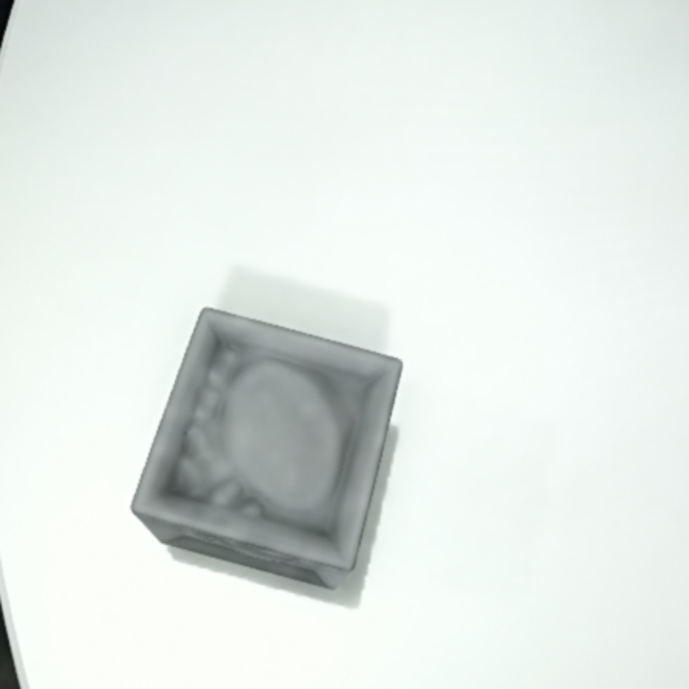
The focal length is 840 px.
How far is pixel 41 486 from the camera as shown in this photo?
251mm

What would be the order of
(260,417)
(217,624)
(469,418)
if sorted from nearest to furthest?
(260,417)
(217,624)
(469,418)

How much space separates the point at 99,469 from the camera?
0.835 feet

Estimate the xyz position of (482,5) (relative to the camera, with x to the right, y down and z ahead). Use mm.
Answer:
(56, -137, 331)

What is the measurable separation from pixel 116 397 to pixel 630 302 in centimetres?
17.4

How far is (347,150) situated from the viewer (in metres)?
0.301

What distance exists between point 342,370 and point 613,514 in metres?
0.106

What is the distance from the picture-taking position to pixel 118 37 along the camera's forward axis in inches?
12.25

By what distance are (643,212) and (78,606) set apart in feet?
0.748

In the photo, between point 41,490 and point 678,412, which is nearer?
point 41,490

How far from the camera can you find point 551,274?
0.290m

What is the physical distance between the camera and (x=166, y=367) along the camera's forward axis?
26.7cm

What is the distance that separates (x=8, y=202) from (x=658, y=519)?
235 mm

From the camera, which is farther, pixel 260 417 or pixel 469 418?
pixel 469 418

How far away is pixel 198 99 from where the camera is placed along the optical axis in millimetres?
304

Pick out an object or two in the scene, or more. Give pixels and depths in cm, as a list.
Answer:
- grey cube (307, 452): 20.6 cm

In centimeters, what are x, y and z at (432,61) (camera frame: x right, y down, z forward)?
(3.4, -11.0, 31.9)

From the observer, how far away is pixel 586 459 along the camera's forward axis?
0.268 m
